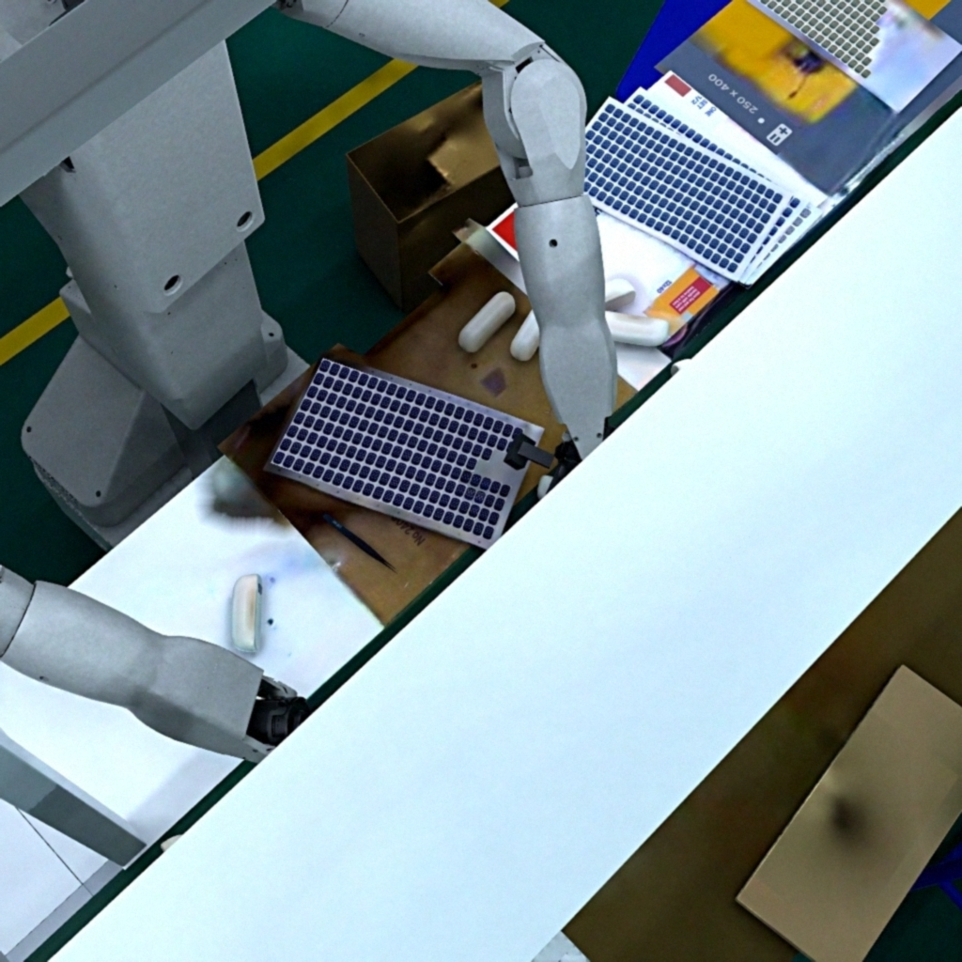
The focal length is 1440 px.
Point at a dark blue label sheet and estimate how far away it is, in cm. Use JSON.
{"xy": [394, 434], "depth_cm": 210.5}
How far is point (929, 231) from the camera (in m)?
1.54
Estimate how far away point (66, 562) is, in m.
2.84
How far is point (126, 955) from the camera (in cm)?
125.6
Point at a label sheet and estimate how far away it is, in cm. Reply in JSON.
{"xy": [646, 101], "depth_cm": 232.7}
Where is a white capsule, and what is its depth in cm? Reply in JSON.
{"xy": [489, 321], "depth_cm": 214.1}
